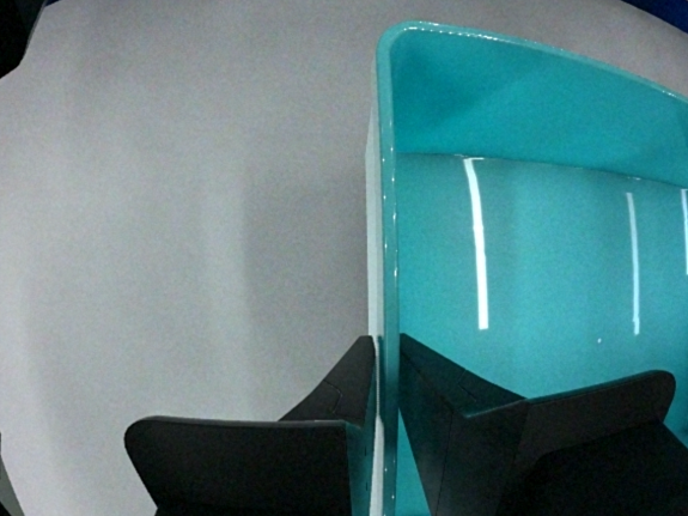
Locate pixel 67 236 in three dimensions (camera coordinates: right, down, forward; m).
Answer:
(-0.192, -0.016, 0.203)

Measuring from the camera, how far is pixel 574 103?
11.7 centimetres

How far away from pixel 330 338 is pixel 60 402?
0.703ft

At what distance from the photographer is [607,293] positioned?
18.5cm

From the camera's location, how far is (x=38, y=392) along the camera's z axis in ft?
0.652

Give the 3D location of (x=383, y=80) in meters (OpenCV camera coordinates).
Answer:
(0.010, -0.046, 0.086)

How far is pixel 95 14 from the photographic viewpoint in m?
0.204

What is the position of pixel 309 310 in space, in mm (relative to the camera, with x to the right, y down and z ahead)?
(-21, 31, 214)

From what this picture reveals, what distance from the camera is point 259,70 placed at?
0.213 m

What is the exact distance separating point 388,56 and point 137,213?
0.623 feet

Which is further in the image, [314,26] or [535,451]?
[314,26]

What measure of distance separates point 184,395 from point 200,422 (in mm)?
205

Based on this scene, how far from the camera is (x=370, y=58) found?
0.218 meters

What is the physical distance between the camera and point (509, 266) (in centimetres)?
18.1

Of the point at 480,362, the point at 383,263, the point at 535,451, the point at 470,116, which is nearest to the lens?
the point at 535,451

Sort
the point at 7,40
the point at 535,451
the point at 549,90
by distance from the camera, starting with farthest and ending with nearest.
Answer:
the point at 549,90 > the point at 535,451 > the point at 7,40

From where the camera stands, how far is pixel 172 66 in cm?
20.9

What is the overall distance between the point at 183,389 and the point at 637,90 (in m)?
0.284

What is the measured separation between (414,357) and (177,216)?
7.08 inches

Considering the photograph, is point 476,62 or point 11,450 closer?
point 476,62

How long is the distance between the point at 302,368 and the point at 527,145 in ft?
0.586

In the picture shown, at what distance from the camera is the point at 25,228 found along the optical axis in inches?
7.87

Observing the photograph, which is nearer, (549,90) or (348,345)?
(549,90)
